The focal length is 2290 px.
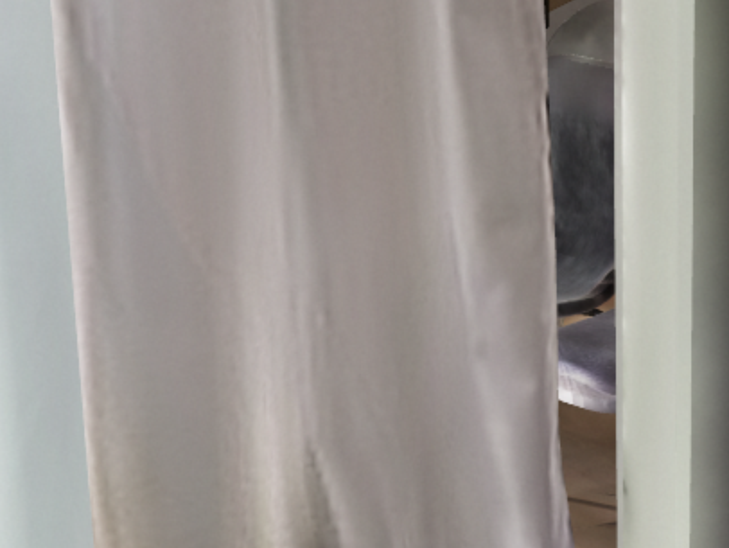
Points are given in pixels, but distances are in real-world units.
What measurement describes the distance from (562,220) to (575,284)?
0.165 meters

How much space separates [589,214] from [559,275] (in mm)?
120

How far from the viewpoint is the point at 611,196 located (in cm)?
389.9

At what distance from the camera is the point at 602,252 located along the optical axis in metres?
3.895

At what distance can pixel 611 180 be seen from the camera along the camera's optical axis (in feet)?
12.788

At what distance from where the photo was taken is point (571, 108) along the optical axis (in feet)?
13.017

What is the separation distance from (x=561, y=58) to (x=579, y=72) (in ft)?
0.172

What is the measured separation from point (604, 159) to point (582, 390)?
0.700m

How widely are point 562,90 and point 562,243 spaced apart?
26.5cm

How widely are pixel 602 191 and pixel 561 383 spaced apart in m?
0.662

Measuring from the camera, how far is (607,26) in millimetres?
4439

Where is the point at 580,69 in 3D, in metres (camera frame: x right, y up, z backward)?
(0.372, 0.352, -3.945)

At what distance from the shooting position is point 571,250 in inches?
155.73

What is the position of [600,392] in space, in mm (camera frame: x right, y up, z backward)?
(343, -172, -3317)

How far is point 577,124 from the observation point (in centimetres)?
396.3

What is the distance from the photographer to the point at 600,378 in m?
3.381

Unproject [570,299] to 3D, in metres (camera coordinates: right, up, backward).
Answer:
(0.340, -0.042, -3.784)

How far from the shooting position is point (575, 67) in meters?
3.955
